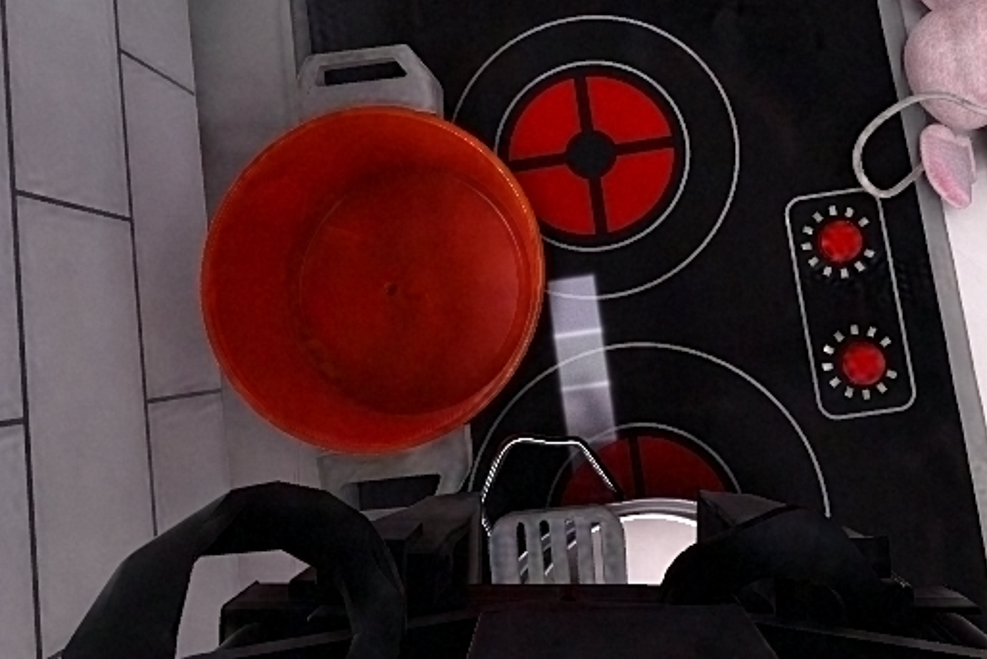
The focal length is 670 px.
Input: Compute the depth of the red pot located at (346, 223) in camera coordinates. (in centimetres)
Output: 20.4 centimetres
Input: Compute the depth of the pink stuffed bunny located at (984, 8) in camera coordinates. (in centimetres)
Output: 18.3 centimetres
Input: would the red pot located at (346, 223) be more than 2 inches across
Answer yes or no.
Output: yes
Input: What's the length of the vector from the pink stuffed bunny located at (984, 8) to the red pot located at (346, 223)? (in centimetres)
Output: 19.2 centimetres
